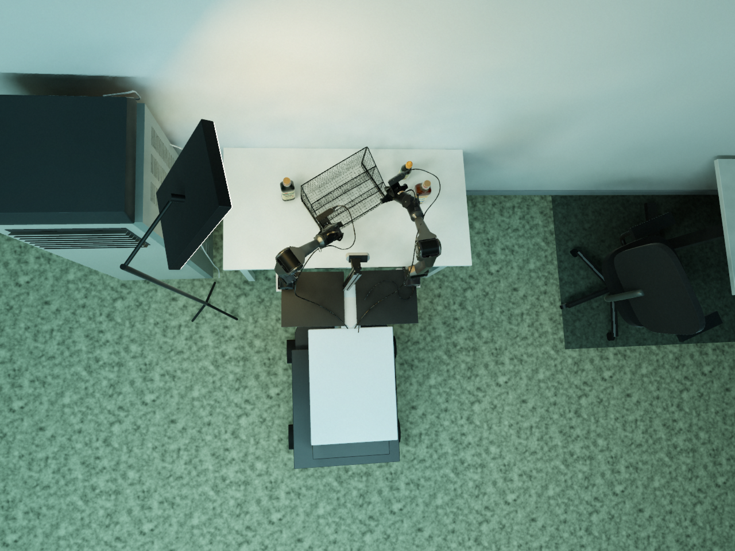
**Question:** If you measured from the camera, would point x=439, y=143 or point x=412, y=15 be closer?
**Answer:** point x=412, y=15

**Question:** Tell me whether point x=322, y=2 is closer to the camera than the black wire rack at x=308, y=210.
**Answer:** Yes

**Question:** what is distance of point x=402, y=160 to the camera
Report lengths in feet.
**Answer:** 8.5

**Question:** How far away from the viewer does point x=685, y=330 sit? Report lengths in feet.
**Answer:** 7.9

**Question:** Depth to point x=570, y=26, please. Report lengths in feet.
**Answer:** 5.4

**Question:** Taking 10 feet as the threshold, is point x=719, y=105 beyond it from the camera?
**Answer:** No

